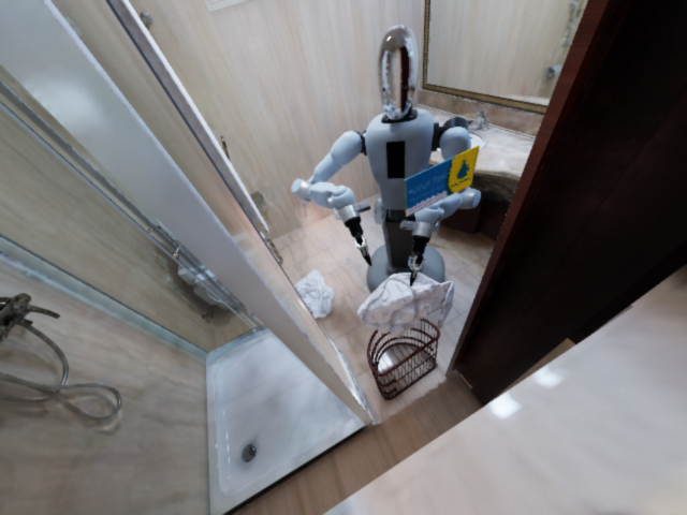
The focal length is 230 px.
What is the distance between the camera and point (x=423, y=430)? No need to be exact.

About 129cm from the camera.

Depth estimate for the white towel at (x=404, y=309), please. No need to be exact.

Its depth is about 97cm.

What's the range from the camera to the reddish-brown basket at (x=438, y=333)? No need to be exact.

Roughly 121cm from the viewpoint.

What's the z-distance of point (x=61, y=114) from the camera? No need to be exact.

Its depth is about 15cm.

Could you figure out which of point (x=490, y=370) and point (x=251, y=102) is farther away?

Point (x=251, y=102) is deeper.

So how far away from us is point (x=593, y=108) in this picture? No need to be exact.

Around 38cm.

